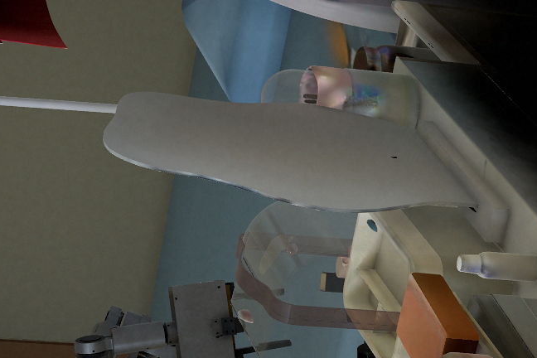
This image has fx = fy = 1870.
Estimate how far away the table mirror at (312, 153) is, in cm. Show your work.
Actual span ~ 53.8 cm
Endpoints: (113, 117), (490, 187)
Apparent span = sqrt((490 - 113)**2 + (187 - 117)**2) = 383 px
Depth = focal length * actual span / apparent span = 1870 * 53.8 / 383 = 262.7 cm
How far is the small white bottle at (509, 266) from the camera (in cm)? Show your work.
Actual span ~ 3.4 cm
Endpoints: (508, 280), (510, 253)
Apparent span = sqrt((510 - 508)**2 + (280 - 253)**2) = 27 px
Depth = focal length * actual span / apparent span = 1870 * 3.4 / 27 = 235.5 cm
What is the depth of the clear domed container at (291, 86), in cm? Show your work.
Actual span ~ 8.4 cm
Endpoints: (264, 85), (318, 87)
Apparent span = sqrt((318 - 264)**2 + (87 - 85)**2) = 54 px
Depth = focal length * actual span / apparent span = 1870 * 8.4 / 54 = 290.9 cm
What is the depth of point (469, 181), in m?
2.63
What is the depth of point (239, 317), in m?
2.57
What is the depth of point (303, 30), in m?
4.21
